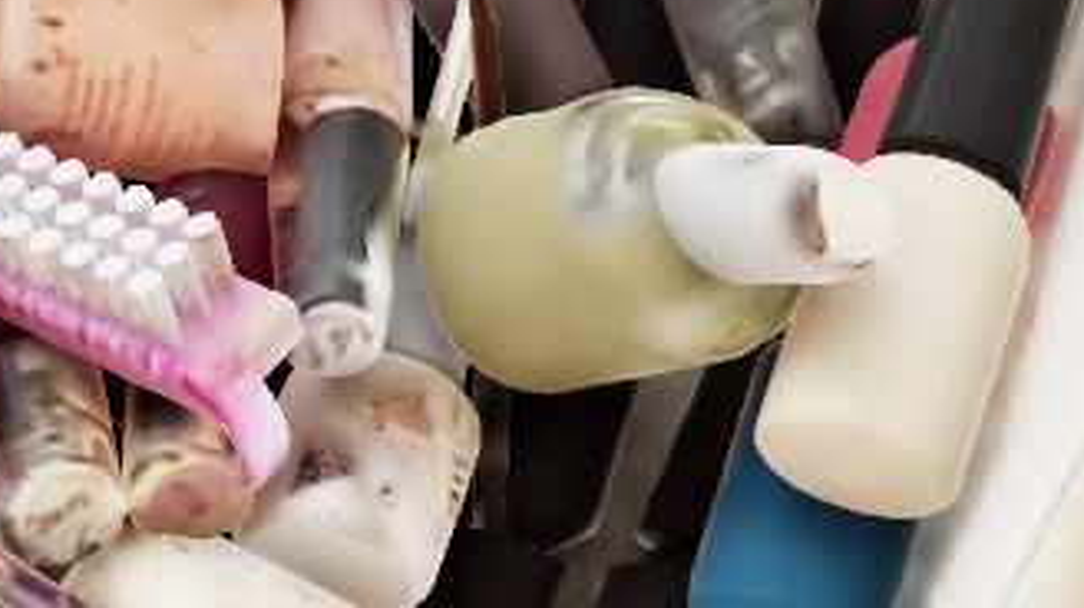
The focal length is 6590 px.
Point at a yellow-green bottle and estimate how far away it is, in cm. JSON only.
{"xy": [563, 199], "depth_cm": 74.1}
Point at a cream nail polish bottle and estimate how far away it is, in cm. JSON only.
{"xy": [890, 391], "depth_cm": 73.2}
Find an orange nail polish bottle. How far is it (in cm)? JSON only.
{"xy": [64, 34], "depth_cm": 76.9}
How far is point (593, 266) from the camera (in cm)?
73.9
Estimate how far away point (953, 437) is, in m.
0.735
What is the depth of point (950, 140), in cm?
74.9
